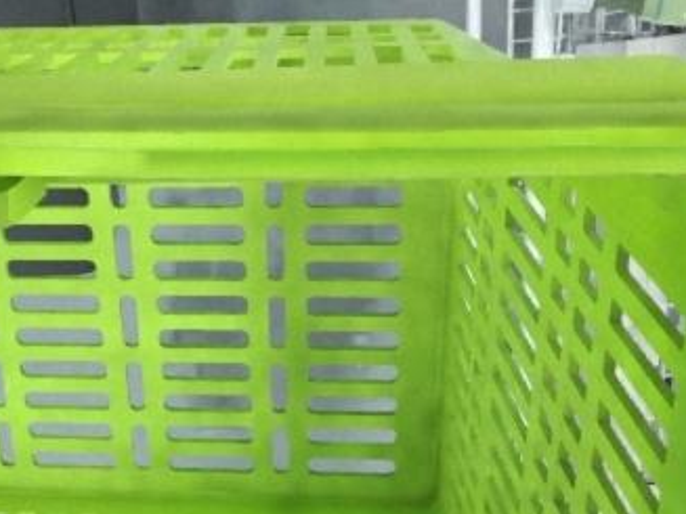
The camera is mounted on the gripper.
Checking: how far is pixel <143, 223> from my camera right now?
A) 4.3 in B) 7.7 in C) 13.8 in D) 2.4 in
C
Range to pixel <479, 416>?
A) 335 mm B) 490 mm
A
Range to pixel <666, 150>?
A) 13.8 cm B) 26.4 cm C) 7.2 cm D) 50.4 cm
A
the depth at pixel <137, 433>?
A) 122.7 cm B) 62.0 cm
A
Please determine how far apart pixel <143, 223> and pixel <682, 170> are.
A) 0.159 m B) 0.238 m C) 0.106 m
B
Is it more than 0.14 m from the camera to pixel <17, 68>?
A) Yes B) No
A
